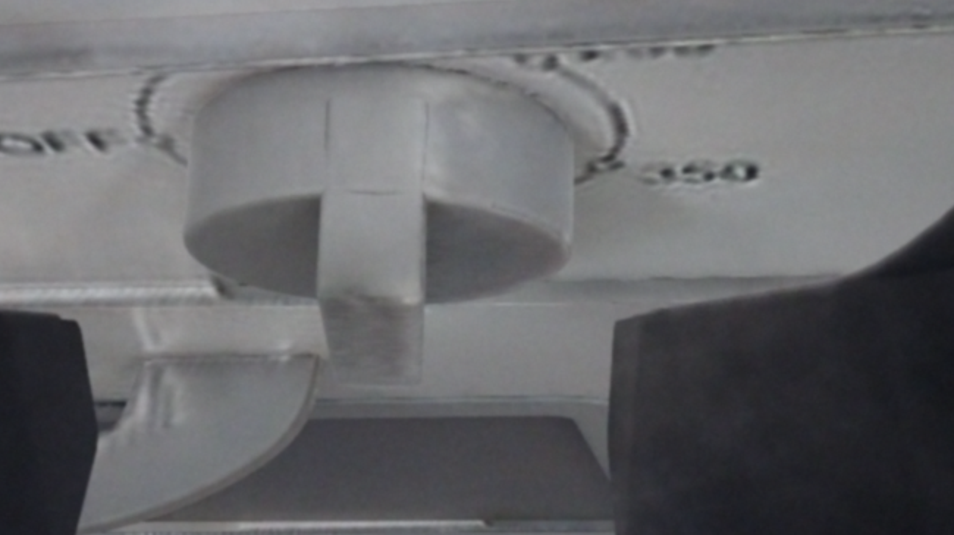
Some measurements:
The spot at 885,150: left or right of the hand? That's right.
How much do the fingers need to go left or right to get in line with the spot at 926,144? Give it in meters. About 0.057 meters right, I think.
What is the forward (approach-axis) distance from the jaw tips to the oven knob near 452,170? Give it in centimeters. I'd say 4.2 centimeters.
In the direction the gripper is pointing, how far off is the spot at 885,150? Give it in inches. Around 2.4 inches to go.
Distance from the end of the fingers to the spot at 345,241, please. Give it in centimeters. I'd put it at 3.8 centimeters.
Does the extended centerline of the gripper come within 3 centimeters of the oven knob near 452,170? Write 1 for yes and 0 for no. 1
